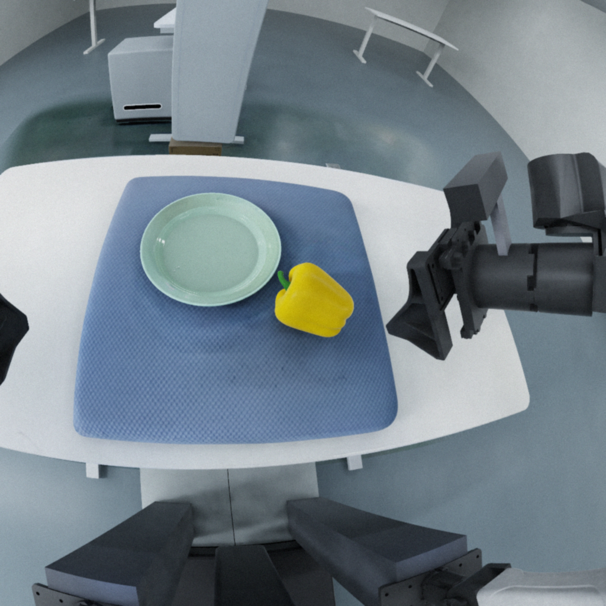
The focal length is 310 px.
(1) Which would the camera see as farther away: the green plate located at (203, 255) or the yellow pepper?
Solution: The green plate.
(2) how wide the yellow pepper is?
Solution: About 98 mm.
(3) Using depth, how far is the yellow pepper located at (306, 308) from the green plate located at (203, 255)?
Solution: About 178 mm.
